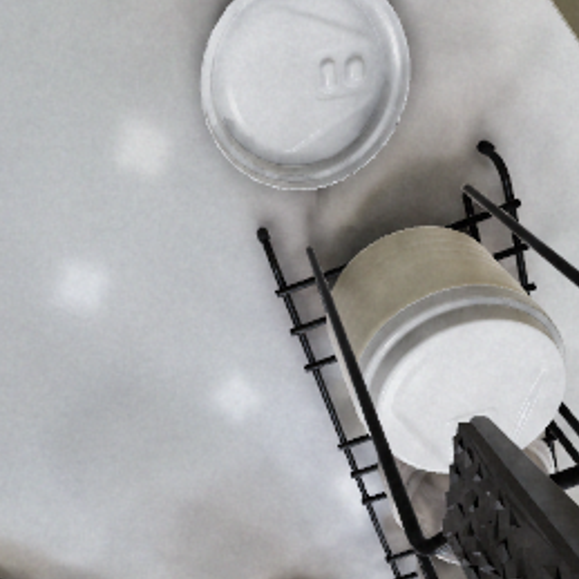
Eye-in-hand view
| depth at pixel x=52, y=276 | 12.9 in. |
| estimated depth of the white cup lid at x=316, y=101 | 12.2 in. |
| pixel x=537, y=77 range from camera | 12.8 in. |
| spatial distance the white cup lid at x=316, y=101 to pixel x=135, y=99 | 3.3 in. |
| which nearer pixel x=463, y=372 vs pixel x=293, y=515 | Pixel x=463, y=372. |
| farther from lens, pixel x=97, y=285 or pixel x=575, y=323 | Pixel x=575, y=323. |
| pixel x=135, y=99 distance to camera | 11.7 in. |
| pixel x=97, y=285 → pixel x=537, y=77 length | 9.6 in. |
